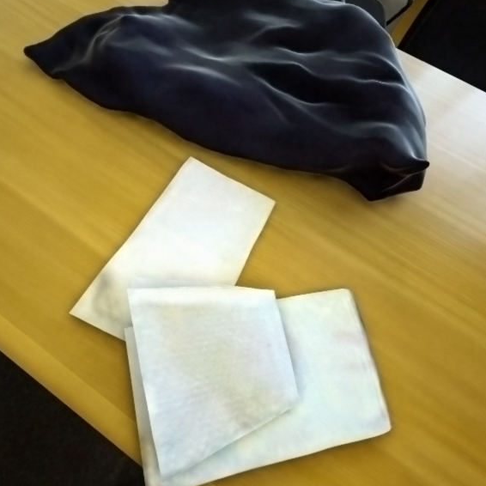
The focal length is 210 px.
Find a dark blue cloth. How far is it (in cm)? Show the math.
Location: (269, 102)
Opposite edges: (102, 11), (424, 113)
Span in pixels = √((424 − 102)² + (113 − 11)²) = 338 px
True span ≈ 43.7 cm
Distance = focal length × true span ÷ span in pixels = 210 × 43.7 ÷ 338 = 27.2 cm
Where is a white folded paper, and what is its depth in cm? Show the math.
Location: (192, 387)
Opposite edges: (142, 380), (288, 351)
Span in pixels = √((288 − 142)² + (380 − 351)²) = 149 px
True span ≈ 10.9 cm
Distance = focal length × true span ÷ span in pixels = 210 × 10.9 ÷ 149 = 15.4 cm
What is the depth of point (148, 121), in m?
0.276
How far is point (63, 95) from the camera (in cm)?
27.3
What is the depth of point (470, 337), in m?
0.224
